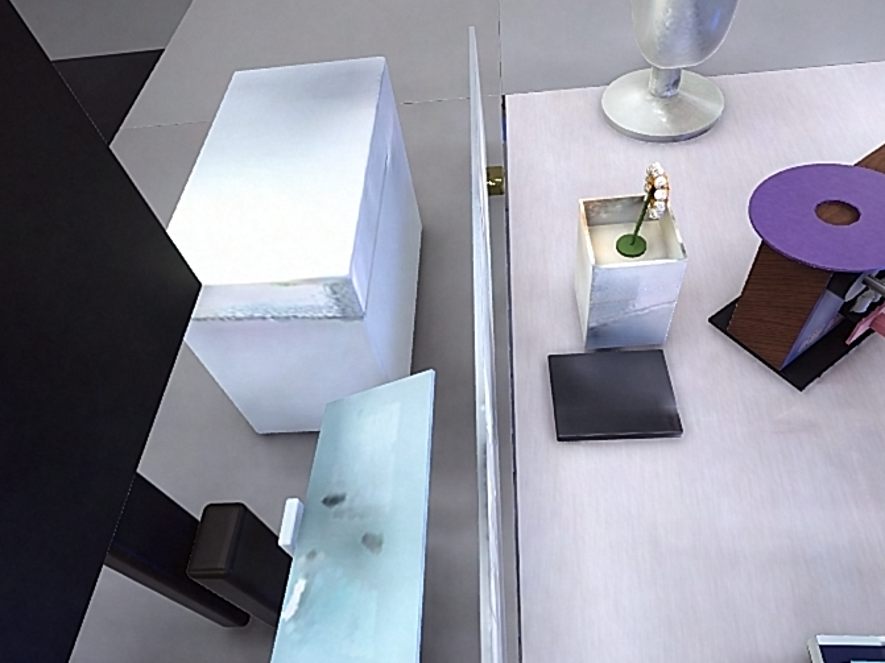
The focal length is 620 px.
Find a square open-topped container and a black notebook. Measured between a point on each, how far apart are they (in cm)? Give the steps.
Square open-topped container: at (608, 290), depth ≈ 54.8 cm
Black notebook: at (613, 409), depth ≈ 57.2 cm
Difference in the image plane ≈ 10.8 cm
Depth difference = 57.2 − 54.8 = 2.4 cm
Straight-line distance = √(difference in the image plane² + depth difference²) = √(10.8² + 2.4²) = 11.1 cm
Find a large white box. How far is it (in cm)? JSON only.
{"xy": [288, 149], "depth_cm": 51.2}
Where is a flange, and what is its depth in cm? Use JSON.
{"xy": [792, 232], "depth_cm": 48.3}
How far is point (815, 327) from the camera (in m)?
0.555
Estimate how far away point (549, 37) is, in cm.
98.9
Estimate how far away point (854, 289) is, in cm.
47.7
